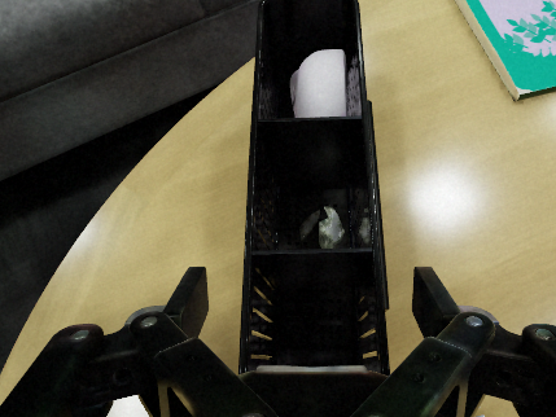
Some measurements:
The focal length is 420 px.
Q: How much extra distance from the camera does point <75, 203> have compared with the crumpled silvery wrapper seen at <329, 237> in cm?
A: 65.0 cm
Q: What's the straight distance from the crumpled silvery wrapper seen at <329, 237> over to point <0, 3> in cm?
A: 58.2 cm
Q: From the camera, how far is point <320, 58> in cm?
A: 25.6 cm
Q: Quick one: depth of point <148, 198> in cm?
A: 33.1 cm
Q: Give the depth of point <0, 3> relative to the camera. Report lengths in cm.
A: 57.5 cm
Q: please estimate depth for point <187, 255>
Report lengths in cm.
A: 31.4 cm
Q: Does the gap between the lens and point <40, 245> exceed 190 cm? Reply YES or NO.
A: NO
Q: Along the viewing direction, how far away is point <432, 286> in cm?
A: 15.3 cm
